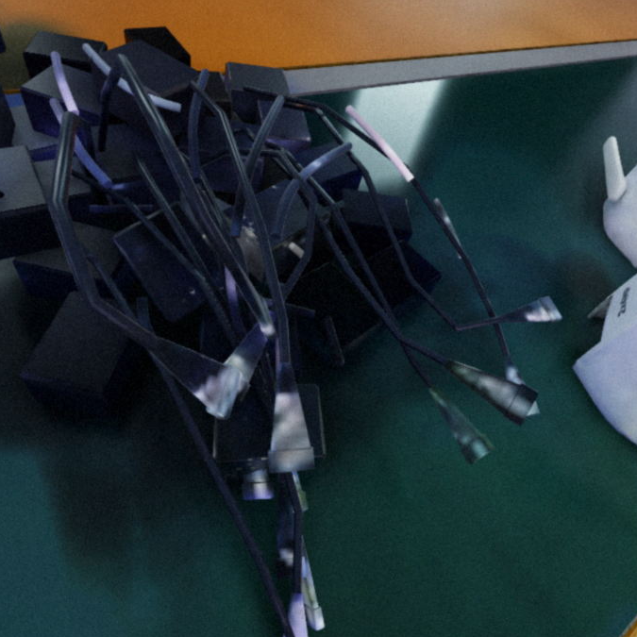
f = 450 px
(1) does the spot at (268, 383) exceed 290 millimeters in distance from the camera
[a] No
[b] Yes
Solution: a
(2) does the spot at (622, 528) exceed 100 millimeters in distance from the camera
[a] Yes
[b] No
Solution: a
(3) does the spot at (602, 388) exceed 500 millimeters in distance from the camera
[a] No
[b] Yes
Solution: a
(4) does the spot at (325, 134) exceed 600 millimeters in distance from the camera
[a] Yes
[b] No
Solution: b
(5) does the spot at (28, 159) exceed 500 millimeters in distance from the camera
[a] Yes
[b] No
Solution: b
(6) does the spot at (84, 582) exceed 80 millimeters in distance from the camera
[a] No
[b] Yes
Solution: b
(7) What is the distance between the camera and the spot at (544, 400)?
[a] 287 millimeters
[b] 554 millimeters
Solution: a
